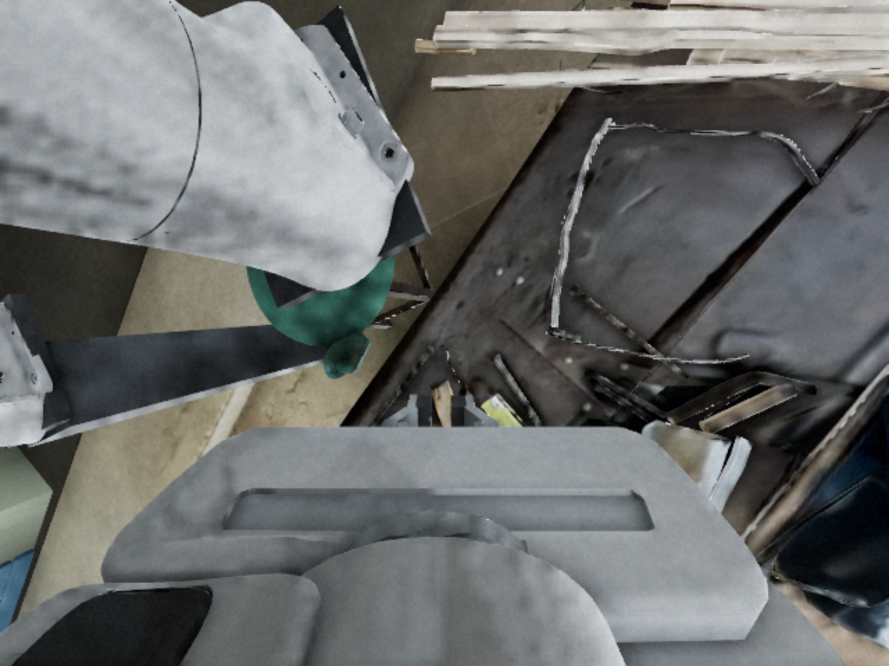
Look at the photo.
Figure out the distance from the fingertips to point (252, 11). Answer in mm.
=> 279
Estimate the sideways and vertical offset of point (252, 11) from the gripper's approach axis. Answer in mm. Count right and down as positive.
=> [-120, -244]
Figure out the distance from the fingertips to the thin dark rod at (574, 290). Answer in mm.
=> 128
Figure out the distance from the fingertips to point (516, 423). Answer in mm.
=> 76
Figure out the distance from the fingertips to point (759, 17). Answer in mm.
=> 260
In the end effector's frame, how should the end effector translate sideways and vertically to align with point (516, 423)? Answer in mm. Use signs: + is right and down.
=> [61, 37]
